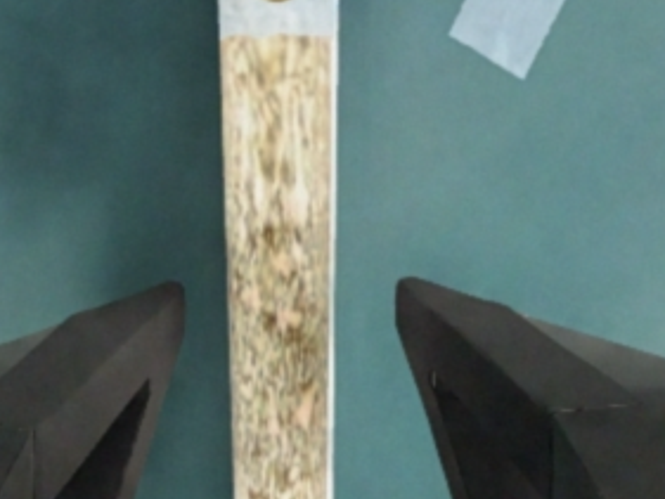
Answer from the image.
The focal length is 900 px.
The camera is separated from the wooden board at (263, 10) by 12.1 cm.
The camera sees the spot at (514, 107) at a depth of 17.9 cm.
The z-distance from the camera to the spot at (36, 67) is 17.7 cm.
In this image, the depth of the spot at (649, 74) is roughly 17.6 cm.
